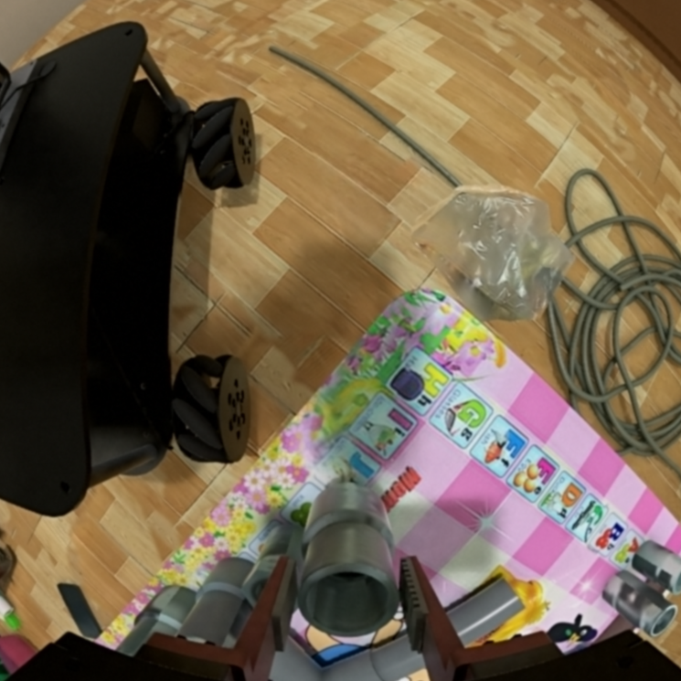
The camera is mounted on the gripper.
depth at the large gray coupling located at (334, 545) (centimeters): 13
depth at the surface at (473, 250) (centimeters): 39
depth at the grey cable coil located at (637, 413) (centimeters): 50
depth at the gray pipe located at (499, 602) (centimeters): 19
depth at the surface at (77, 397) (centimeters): 26
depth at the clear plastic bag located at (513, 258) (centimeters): 40
